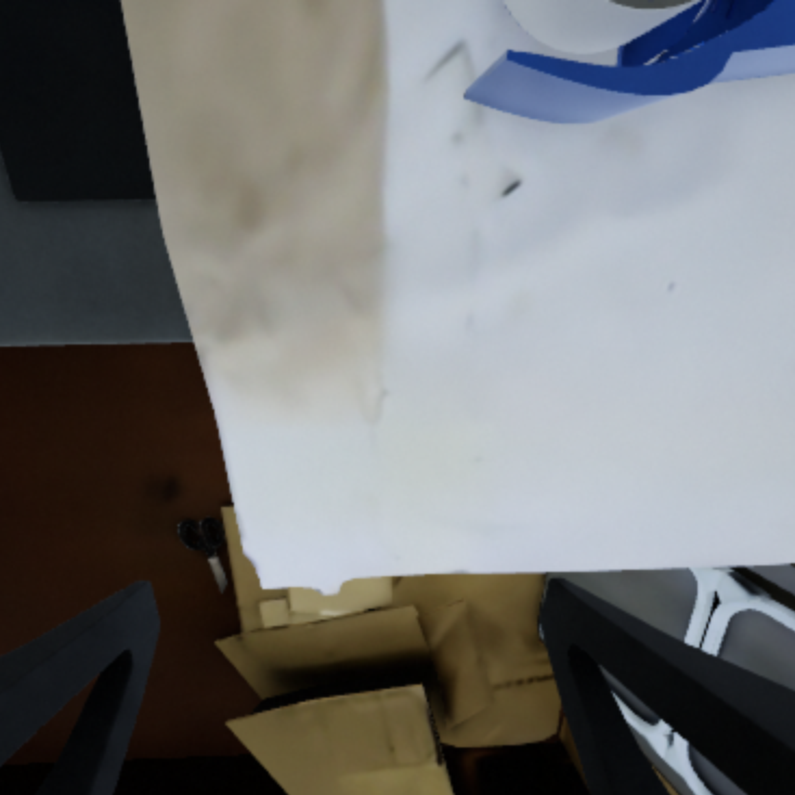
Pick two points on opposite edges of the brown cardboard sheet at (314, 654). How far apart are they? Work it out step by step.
Real span: about 40.6 cm
Opposite edges: (225, 654), (430, 654)
Apparent span = 430 - 225 = 205 px
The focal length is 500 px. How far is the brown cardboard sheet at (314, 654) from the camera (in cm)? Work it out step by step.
Depth = focal length * real span / apparent span = 500 * 40.6 / 205 = 99.0 cm
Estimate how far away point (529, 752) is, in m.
1.145
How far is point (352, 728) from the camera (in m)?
0.838
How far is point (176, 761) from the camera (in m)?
1.147
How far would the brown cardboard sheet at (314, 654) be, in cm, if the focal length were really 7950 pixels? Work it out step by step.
Depth = focal length * real span / apparent span = 7950 * 40.6 / 205 = 1574.5 cm
